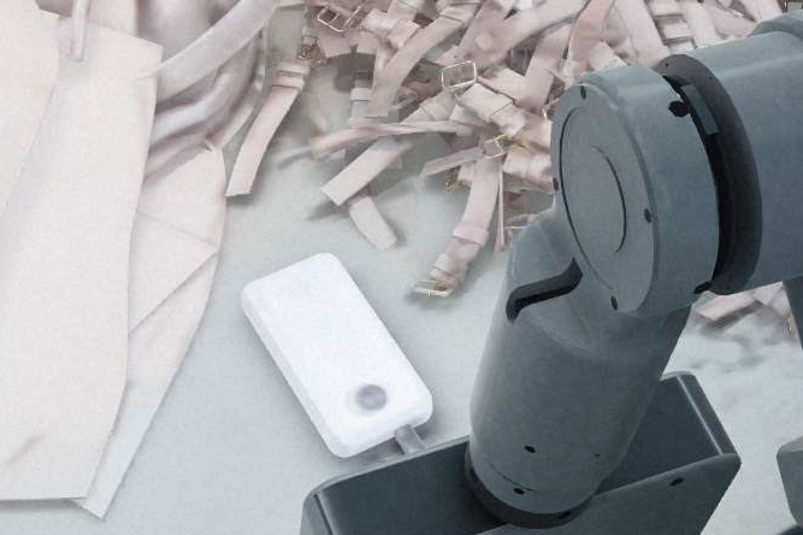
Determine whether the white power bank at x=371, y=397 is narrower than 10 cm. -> Yes.
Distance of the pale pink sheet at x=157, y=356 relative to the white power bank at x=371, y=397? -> Approx. 15.4 cm.
